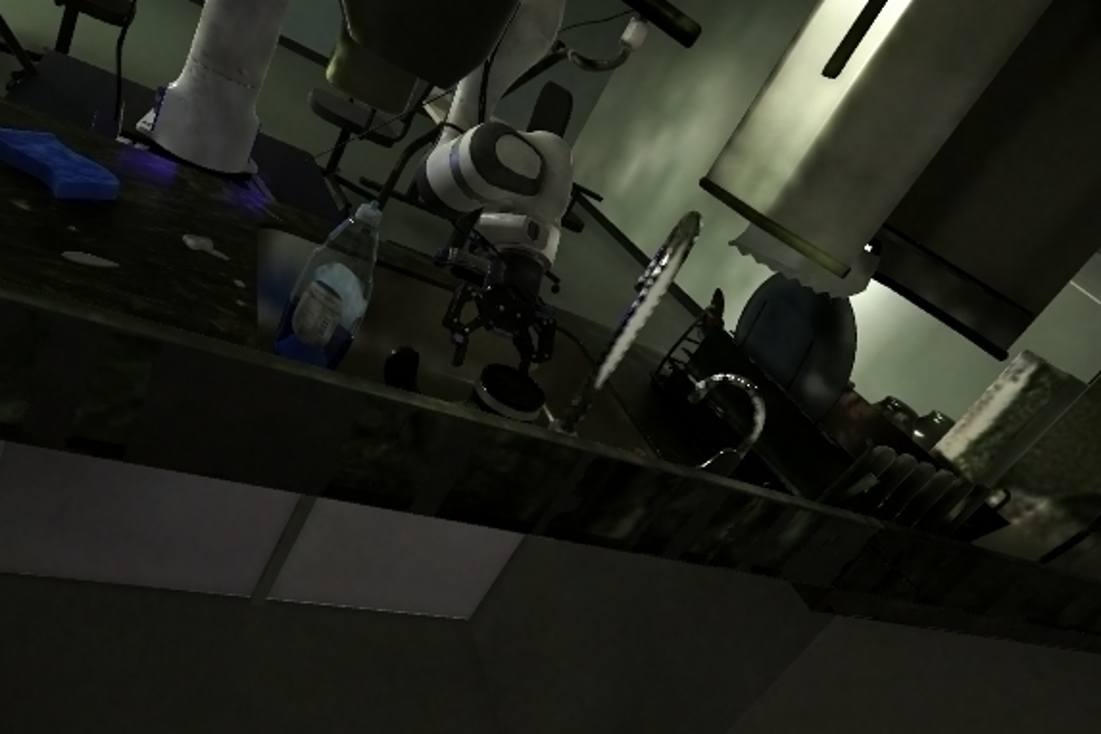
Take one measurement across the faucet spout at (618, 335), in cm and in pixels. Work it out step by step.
Real size: about 23.3 cm
Edge pixels: (560, 426), (699, 212)
Apparent size = sqrt((699 - 560)^2 + (426 - 212)^2) = 255 px
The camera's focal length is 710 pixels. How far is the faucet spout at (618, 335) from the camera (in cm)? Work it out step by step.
Distance from the camera = focal length * real size / apparent size = 710 * 23.3 / 255 = 64.9 cm
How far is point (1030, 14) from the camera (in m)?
0.498
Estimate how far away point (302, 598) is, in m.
1.425
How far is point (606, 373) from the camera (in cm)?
64.9
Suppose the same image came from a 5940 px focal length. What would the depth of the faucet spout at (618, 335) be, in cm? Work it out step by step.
Distance from the camera = focal length * real size / apparent size = 5940 * 23.3 / 255 = 542.8 cm
